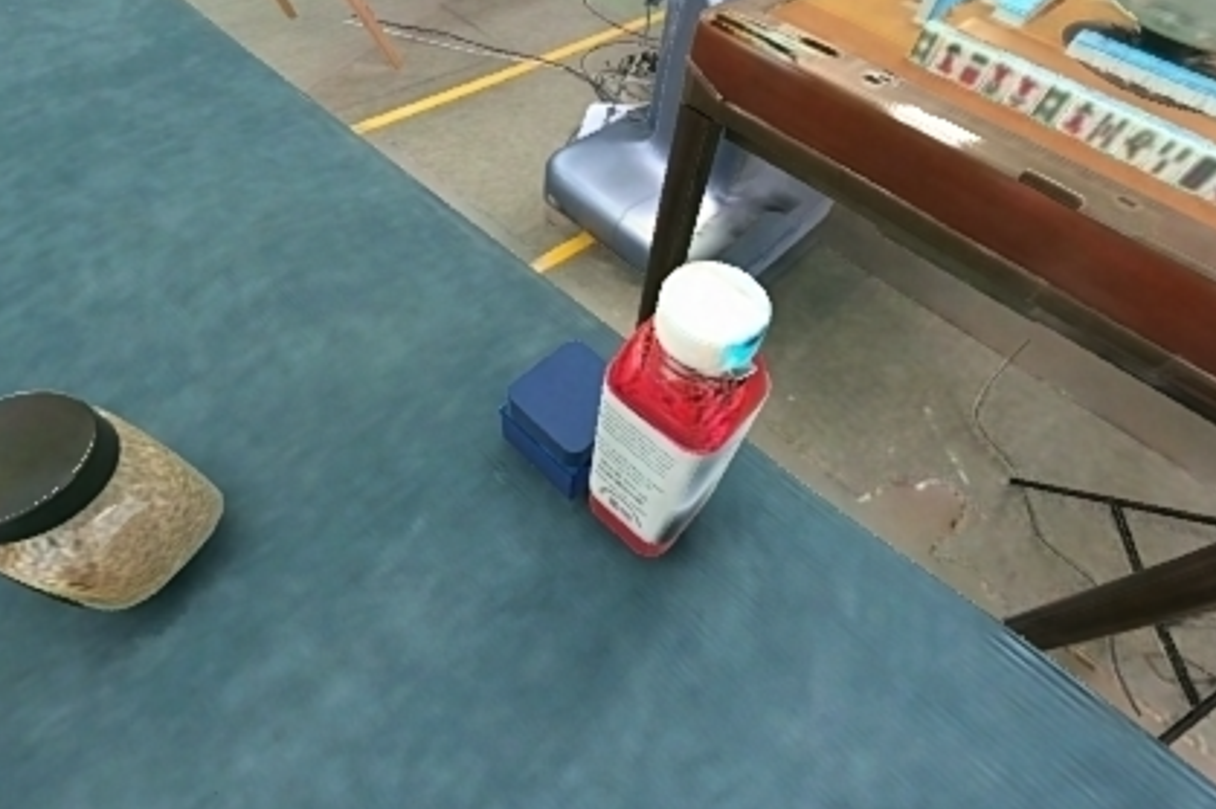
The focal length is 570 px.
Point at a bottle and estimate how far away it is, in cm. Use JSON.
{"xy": [671, 442], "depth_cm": 23.1}
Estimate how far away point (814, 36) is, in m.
0.751
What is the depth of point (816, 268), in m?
1.596
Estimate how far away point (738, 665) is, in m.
0.310
